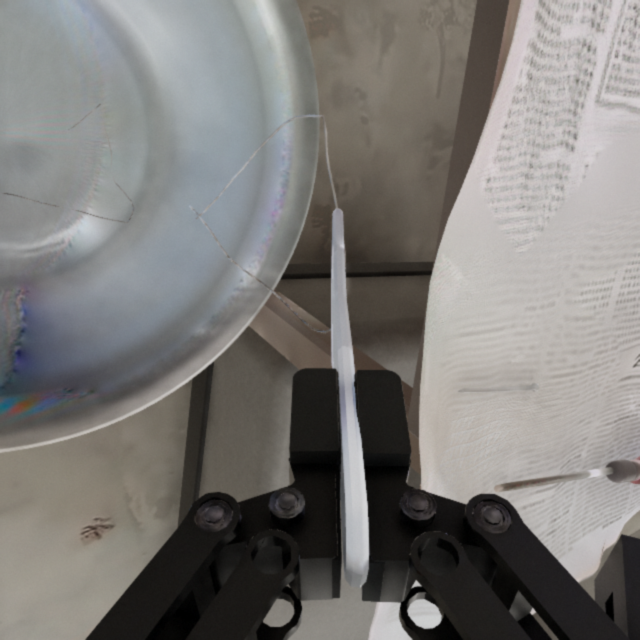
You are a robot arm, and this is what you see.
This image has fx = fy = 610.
the red handled screwdriver near 631,475 depth estimate:
35.5 centimeters
the steel nail near 512,388 depth estimate:
27.7 centimeters
end effector lateral offset to the red handled screwdriver near 631,475:
right by 17.6 centimeters
lateral correction for the steel nail near 512,388:
right
